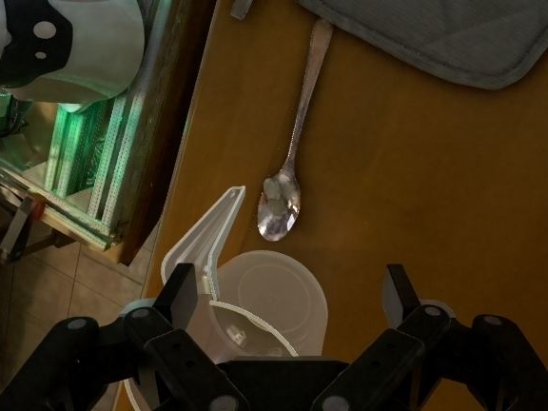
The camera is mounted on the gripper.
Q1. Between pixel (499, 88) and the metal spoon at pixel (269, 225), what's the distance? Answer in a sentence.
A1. Between pixel (499, 88) and the metal spoon at pixel (269, 225), the distance is 197 millimetres.

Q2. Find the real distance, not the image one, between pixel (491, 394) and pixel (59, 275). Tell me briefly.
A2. The distance separating pixel (491, 394) and pixel (59, 275) is roughly 1943 millimetres.

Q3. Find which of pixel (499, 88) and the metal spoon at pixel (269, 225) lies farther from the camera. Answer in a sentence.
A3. Of pixel (499, 88) and the metal spoon at pixel (269, 225), the one sitting further away is the metal spoon at pixel (269, 225).

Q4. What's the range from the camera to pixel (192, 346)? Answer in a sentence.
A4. From the viewpoint of this photo, pixel (192, 346) is 115 millimetres away.

